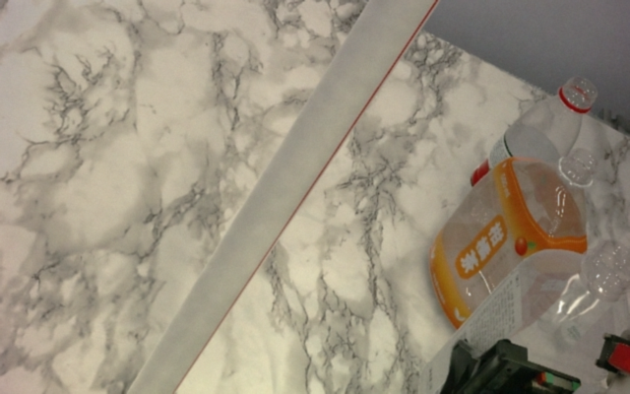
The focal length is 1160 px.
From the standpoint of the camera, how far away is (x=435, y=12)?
1.321 metres

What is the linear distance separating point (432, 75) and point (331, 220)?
0.275m

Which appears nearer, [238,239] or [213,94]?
[238,239]

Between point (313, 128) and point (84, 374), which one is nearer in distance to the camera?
point (313, 128)

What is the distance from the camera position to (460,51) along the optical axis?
1.272 meters

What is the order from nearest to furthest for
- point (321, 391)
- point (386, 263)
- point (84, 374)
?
point (84, 374) → point (321, 391) → point (386, 263)

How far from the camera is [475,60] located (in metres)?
1.274

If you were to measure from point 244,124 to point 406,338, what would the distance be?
0.803ft

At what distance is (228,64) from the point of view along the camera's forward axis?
109.2cm

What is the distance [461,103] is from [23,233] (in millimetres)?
520

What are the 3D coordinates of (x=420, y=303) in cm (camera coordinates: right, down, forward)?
(9.1, 9.2, 99.8)

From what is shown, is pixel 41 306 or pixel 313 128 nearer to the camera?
pixel 313 128

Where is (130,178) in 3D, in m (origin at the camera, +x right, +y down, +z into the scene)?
(-0.151, -0.015, 0.948)

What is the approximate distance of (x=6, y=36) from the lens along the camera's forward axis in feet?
3.253

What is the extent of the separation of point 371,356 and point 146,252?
0.199 meters

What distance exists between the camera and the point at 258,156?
40.54 inches

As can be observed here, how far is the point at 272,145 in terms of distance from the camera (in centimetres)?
104.6

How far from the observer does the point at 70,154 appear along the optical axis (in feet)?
3.077

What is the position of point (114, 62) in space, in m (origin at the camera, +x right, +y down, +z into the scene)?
(-0.178, -0.119, 1.028)

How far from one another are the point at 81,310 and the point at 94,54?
275 millimetres

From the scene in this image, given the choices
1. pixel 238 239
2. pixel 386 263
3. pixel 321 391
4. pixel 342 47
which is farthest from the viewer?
pixel 386 263

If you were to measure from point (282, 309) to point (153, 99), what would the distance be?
0.229 metres

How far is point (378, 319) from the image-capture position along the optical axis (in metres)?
0.965
